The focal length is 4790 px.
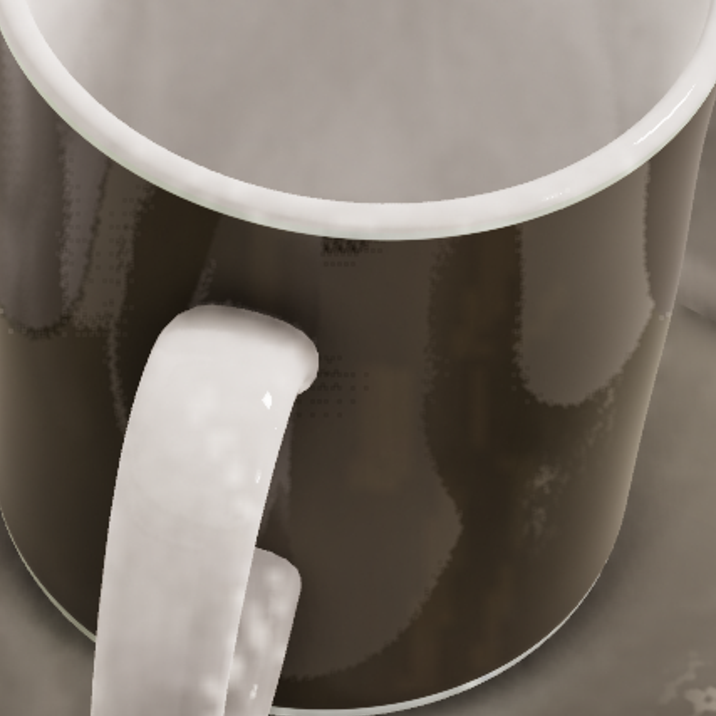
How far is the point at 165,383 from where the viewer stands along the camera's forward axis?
1.740ft

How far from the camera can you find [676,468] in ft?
2.10

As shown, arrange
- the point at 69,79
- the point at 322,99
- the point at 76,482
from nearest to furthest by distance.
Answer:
1. the point at 69,79
2. the point at 76,482
3. the point at 322,99

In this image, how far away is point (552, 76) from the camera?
617 mm

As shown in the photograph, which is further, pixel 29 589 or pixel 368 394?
pixel 29 589

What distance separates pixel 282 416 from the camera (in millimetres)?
530

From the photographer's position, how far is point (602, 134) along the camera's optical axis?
0.61 metres

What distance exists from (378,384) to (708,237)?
106mm

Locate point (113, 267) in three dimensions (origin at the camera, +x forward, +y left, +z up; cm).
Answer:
(55.3, 2.8, 1.0)

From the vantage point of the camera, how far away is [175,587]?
1.742 ft

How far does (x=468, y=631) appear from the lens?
0.60m

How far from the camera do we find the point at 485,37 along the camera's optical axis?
0.62 metres

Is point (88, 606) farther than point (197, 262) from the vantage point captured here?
Yes

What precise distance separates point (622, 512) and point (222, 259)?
0.333 ft

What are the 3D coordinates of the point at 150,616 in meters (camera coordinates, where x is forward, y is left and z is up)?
(0.534, 0.023, -0.029)

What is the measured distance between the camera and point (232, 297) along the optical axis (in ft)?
1.79

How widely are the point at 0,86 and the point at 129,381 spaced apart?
1.50 inches

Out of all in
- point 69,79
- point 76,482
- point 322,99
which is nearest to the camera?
point 69,79

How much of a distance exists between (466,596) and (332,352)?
5.6 centimetres

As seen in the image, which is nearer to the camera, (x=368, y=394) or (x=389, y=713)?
(x=368, y=394)

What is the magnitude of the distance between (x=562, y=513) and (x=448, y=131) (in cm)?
6.7

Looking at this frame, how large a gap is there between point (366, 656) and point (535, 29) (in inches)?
3.31

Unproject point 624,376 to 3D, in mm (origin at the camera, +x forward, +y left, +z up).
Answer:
(581, -32, -2)
